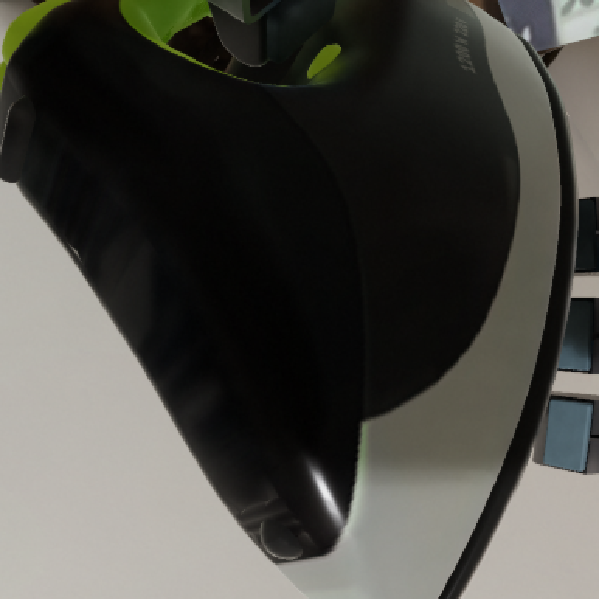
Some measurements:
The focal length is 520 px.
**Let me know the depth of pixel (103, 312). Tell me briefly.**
I'd say 29.4 centimeters.

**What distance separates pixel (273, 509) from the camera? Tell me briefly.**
Roughly 7.4 centimeters from the viewpoint.

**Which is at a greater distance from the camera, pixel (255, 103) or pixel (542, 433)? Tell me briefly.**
Probably pixel (542, 433).

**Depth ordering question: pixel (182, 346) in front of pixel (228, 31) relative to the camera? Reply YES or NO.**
YES

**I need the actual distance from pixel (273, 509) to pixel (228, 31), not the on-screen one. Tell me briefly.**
About 10.0 centimeters, straight-line.

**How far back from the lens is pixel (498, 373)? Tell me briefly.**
7.9 centimeters or so.

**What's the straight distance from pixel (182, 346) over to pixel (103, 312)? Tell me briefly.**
Looks like 23.6 centimeters.

